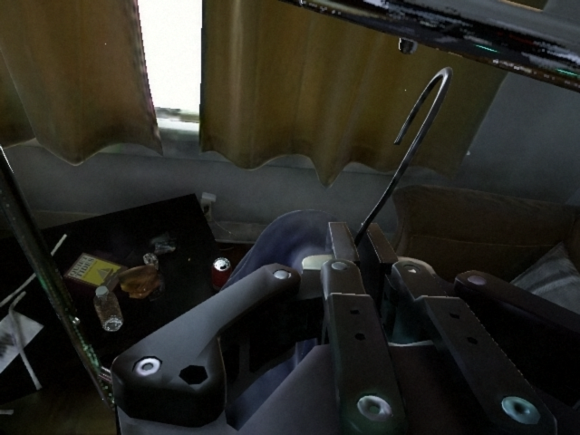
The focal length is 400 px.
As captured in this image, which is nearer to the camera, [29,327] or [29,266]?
[29,327]

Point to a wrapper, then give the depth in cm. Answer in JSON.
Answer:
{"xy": [167, 243], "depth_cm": 147.8}

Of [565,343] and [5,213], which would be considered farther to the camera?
[5,213]

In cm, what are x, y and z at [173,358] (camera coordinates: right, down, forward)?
(-2.4, 2.9, 8.4)

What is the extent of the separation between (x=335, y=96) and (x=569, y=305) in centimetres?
105.2

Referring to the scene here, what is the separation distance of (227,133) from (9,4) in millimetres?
676

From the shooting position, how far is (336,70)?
1.25 m

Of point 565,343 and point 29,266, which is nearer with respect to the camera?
point 565,343

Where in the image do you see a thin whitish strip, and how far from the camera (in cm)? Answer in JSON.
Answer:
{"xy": [28, 368], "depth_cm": 115.2}

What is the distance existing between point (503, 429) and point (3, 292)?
1.59 meters

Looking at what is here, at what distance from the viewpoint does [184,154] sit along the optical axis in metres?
1.62

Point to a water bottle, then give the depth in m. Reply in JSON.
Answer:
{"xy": [109, 313], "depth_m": 1.186}

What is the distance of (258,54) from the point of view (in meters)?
1.14

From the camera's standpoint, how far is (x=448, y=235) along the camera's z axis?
4.807 feet

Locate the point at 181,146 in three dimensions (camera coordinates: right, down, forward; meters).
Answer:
(-0.428, -0.281, 1.590)

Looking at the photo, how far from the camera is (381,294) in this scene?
137 millimetres

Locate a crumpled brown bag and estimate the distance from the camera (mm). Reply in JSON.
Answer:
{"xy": [145, 279], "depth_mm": 1328}

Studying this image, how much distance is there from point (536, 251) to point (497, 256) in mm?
155

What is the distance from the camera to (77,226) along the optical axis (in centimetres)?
152.8

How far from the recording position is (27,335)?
1.22 metres

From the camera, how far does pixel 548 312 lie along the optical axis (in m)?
0.11
